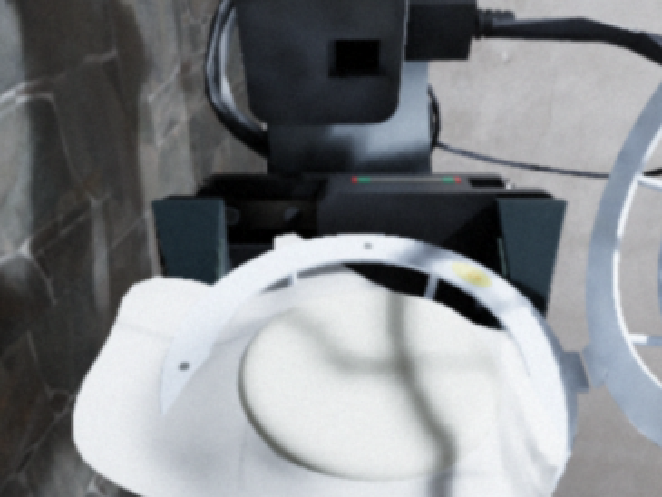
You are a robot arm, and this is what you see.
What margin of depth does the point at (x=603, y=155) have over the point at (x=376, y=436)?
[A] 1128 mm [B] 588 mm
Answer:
[A] 1128 mm
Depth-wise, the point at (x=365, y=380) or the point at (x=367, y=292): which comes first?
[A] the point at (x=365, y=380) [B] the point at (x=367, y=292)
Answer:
[A] the point at (x=365, y=380)
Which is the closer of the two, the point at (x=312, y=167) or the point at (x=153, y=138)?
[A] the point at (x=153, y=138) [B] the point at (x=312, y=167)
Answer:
[B] the point at (x=312, y=167)
